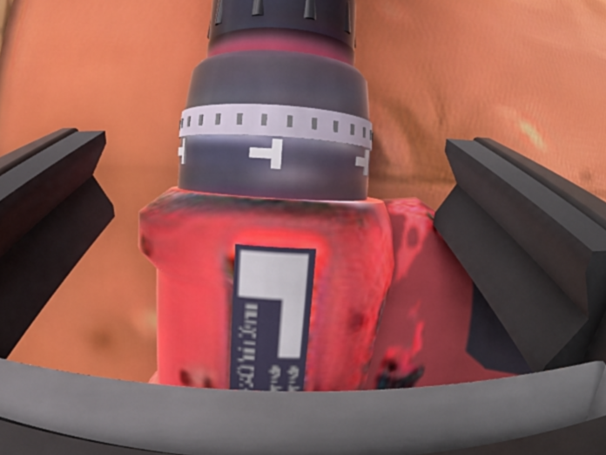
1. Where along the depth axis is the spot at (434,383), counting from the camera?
about 10.2 cm
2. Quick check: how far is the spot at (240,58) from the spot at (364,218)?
about 4.3 cm
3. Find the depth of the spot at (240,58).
about 8.4 cm
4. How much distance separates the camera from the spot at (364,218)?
about 8.9 cm
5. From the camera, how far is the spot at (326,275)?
about 8.6 cm
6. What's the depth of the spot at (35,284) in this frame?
about 6.0 cm
